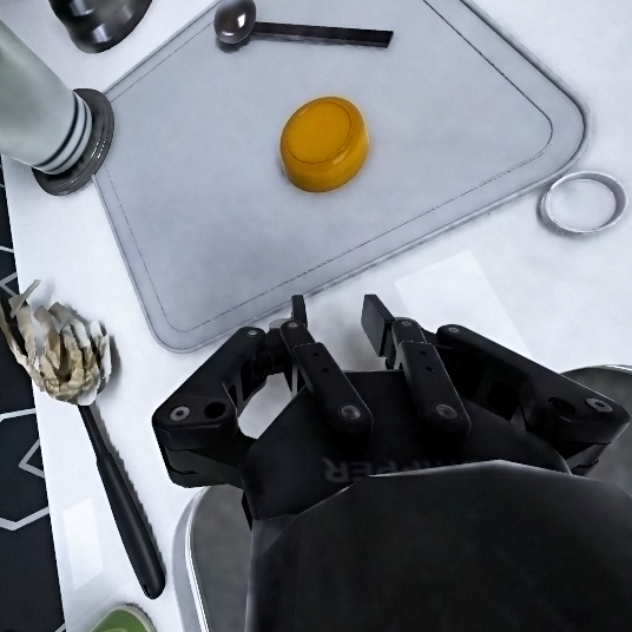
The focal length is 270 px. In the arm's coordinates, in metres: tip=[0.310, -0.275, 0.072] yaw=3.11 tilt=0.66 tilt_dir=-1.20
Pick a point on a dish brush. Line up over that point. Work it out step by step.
Dish brush: pixel (65, 369)
Spot straight below the gripper: (340, 317)
Gap right in the picture ≈ -0.268 m
Gap up in the picture ≈ -0.042 m
Picture right, in the arm's axes = (cos(yaw), sin(yaw)) = (cos(3.11), sin(3.11)) = (-1.000, 0.032)
Picture up, in the arm's axes = (-sin(yaw), cos(yaw)) = (-0.032, -1.000)
Move = gap right × picture right + gap up × picture up = -0.268 × (-1.000, 0.032) + (-0.042) × (-0.032, -1.000) = (0.269, 0.033) m
Goal = tip + move = (0.310, -0.275) + (0.269, 0.033) = (0.579, -0.242) m
Length of the move = √(0.269² + 0.033²) = 0.271 m
Lined up to begin with (within 0.02 m)? 0.271 ≥ 0.02, so no
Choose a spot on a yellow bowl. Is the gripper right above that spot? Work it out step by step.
Yellow bowl: pixel (336, 126)
Spot straight below the gripper: (340, 317)
Gap right in the picture ≈ 0.006 m
Gap up in the picture ≈ 0.151 m
Picture right, in the arm's axes = (cos(yaw), sin(yaw)) = (cos(3.11), sin(3.11)) = (-1.000, 0.032)
Picture up, in the arm's axes = (-sin(yaw), cos(yaw)) = (-0.032, -1.000)
Move = gap right × picture right + gap up × picture up = 0.006 × (-1.000, 0.032) + 0.151 × (-0.032, -1.000) = (-0.011, -0.151) m
Goal = tip + move = (0.310, -0.275) + (-0.011, -0.151) = (0.299, -0.426) m
Length of the move = √((-0.011)² + (-0.151)²) = 0.151 m
Lined up (within 0.02 m)? 0.151 ≥ 0.02, so no
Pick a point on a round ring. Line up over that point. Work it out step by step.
Round ring: pixel (598, 197)
Spot straight below the gripper: (340, 317)
Gap right in the picture ≈ 0.175 m
Gap up in the picture ≈ 0.073 m
Picture right, in the arm's axes = (cos(yaw), sin(yaw)) = (cos(3.11), sin(3.11)) = (-1.000, 0.032)
Picture up, in the arm's axes = (-sin(yaw), cos(yaw)) = (-0.032, -1.000)
Move = gap right × picture right + gap up × picture up = 0.175 × (-1.000, 0.032) + 0.073 × (-0.032, -1.000) = (-0.177, -0.067) m
Goal = tip + move = (0.310, -0.275) + (-0.177, -0.067) = (0.133, -0.342) m
Length of the move = √((-0.177)² + (-0.067)²) = 0.189 m
Lined up to begin with (within 0.02 m)? 0.189 ≥ 0.02, so no
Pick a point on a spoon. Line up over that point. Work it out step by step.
Spoon: pixel (231, 14)
Spot straight below the gripper: (340, 317)
Gap right in the picture ≈ -0.091 m
Gap up in the picture ≈ 0.303 m
Picture right, in the arm's axes = (cos(yaw), sin(yaw)) = (cos(3.11), sin(3.11)) = (-1.000, 0.032)
Picture up, in the arm's axes = (-sin(yaw), cos(yaw)) = (-0.032, -1.000)
Move = gap right × picture right + gap up × picture up = -0.091 × (-1.000, 0.032) + 0.303 × (-0.032, -1.000) = (0.081, -0.306) m
Goal = tip + move = (0.310, -0.275) + (0.081, -0.306) = (0.391, -0.581) m
Length of the move = √(0.081² + (-0.306)²) = 0.317 m
Lined up to begin with (within 0.02 m)? 0.317 ≥ 0.02, so no
